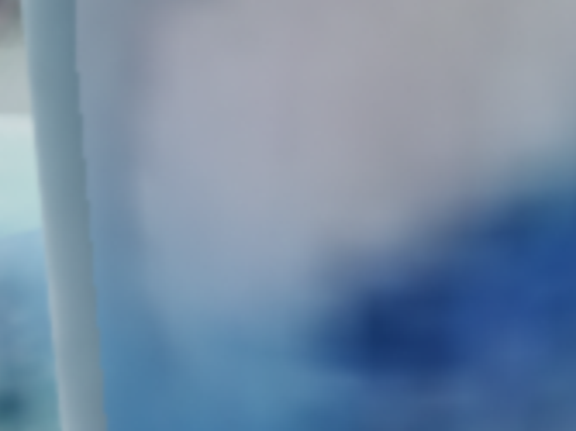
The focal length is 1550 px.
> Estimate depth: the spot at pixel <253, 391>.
12.9cm
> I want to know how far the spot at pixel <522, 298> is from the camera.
12.4cm
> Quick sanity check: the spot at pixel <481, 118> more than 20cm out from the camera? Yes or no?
No
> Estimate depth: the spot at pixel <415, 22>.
11.5cm
